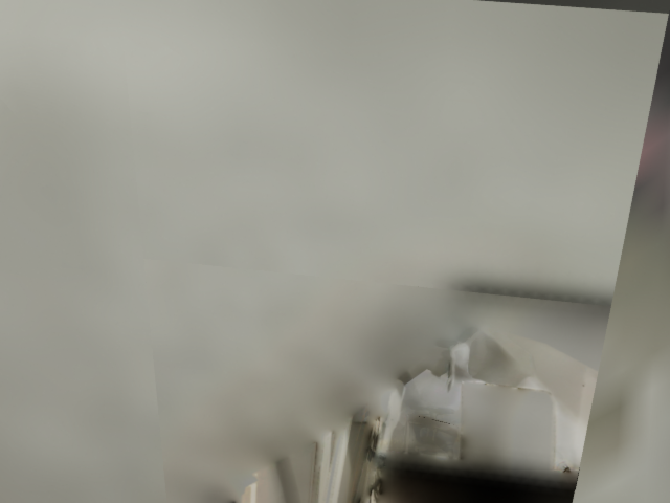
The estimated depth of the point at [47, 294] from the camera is 8.8 feet.
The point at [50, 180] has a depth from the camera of 8.2 feet.
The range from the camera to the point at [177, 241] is 8.3 feet.
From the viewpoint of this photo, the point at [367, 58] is 7.2 feet away.
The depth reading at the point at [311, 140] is 7.6 feet.
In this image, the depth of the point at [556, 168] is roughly 7.5 feet.
